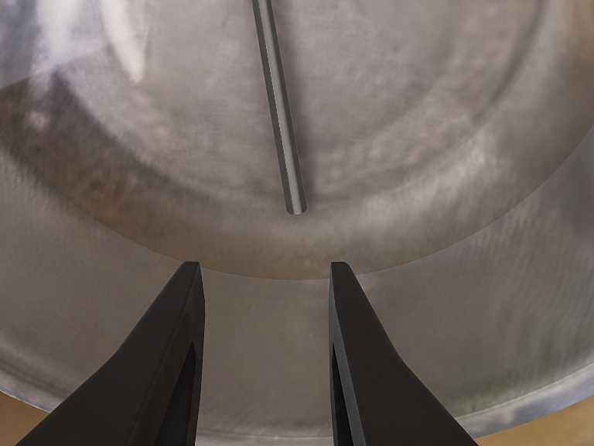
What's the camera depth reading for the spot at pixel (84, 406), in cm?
About 9.0 cm.

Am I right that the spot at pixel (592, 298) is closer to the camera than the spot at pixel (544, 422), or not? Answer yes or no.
Yes.

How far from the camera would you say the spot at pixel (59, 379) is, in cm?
About 22.2 cm.

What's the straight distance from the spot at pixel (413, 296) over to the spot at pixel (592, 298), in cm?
About 6.0 cm.

